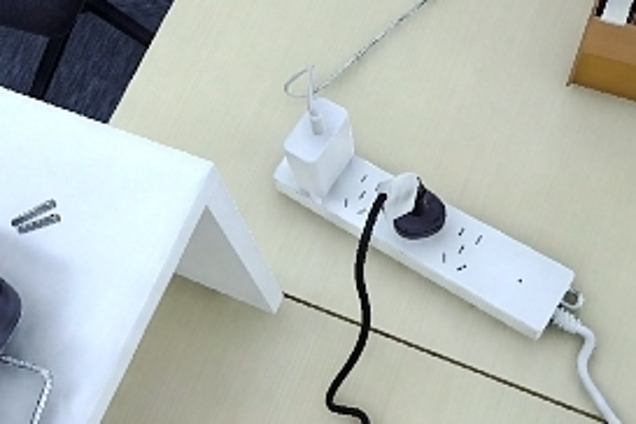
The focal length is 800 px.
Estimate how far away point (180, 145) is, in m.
0.695
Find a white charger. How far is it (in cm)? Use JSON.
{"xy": [331, 147], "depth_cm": 57.1}
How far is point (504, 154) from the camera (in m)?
0.626
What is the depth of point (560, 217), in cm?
59.6
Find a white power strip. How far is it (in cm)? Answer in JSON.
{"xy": [499, 264], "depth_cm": 56.5}
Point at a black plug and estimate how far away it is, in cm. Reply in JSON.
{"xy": [425, 217], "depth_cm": 56.9}
